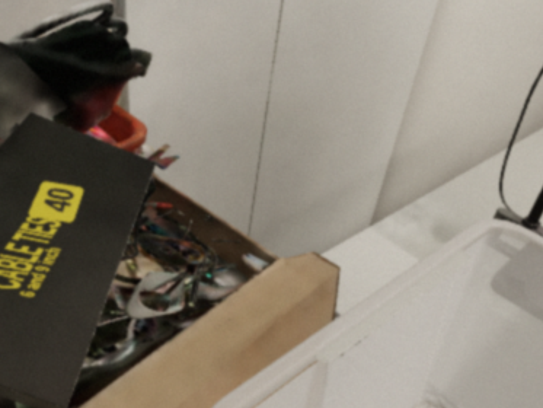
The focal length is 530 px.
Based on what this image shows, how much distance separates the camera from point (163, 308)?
50.4 centimetres

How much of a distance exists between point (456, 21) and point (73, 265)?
1.673m

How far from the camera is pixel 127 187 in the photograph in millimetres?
483

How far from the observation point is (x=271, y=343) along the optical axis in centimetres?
48.3

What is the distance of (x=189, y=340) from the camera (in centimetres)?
42.7

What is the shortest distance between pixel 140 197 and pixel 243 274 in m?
0.142

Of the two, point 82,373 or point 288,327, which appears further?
point 288,327

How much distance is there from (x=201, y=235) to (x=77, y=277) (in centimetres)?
19.9

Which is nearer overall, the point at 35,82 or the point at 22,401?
the point at 22,401

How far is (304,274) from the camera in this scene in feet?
1.722

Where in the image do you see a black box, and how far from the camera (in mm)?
(54,233), 421 mm

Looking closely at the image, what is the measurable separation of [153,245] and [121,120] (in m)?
0.216

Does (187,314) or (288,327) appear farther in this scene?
(288,327)

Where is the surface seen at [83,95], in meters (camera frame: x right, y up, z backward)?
(-0.241, 0.138, -0.654)

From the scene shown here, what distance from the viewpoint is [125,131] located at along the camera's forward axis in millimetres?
699

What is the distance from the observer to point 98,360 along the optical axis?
0.415 m

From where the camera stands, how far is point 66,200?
0.446 metres

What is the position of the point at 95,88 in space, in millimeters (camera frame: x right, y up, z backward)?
(-229, 149, -662)
